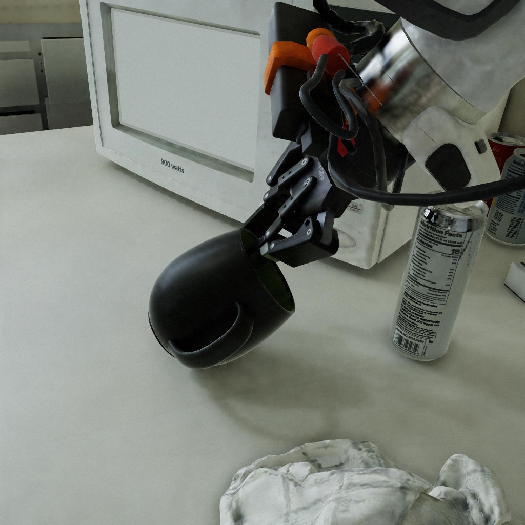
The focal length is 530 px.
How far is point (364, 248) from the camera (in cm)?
60.9
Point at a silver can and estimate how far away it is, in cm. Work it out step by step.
Location: (459, 234)
Edges: (404, 269), (467, 284)
Apparent size = √((467 − 404)² + (284 − 269)²) = 65 px
True size ≈ 5.6 cm
Distance from the camera = focal length × true size ÷ apparent size = 530 × 5.6 ÷ 65 = 45.7 cm
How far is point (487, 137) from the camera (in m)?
0.794
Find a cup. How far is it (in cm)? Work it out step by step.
Location: (208, 308)
Edges: (184, 252), (249, 351)
Apparent size = √((249 − 184)² + (351 − 252)²) = 118 px
True size ≈ 10.0 cm
Distance from the camera = focal length × true size ÷ apparent size = 530 × 10.0 ÷ 118 = 44.9 cm
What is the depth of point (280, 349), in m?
0.510
